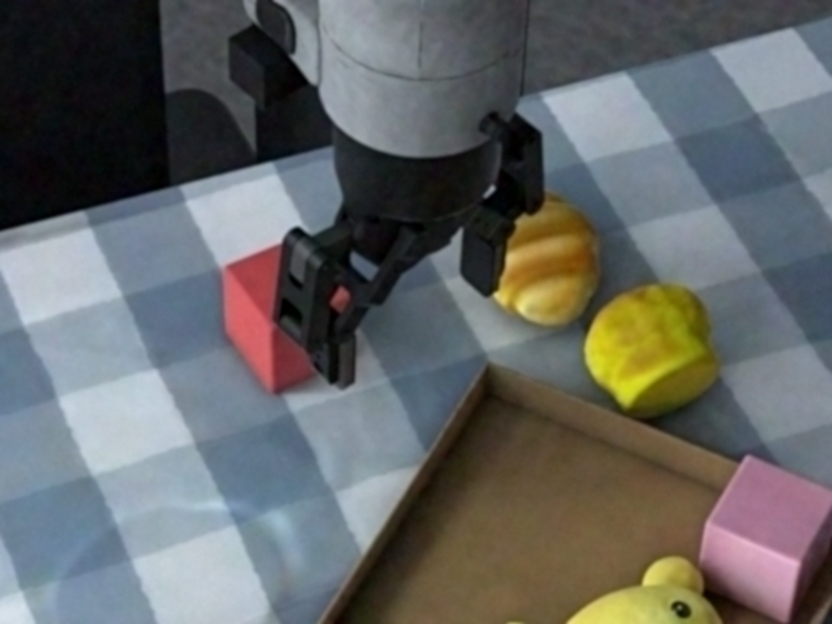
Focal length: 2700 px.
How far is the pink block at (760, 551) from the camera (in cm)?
129.2
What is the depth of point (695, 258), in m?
1.440
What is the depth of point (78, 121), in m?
1.716
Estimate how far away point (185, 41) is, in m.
2.614
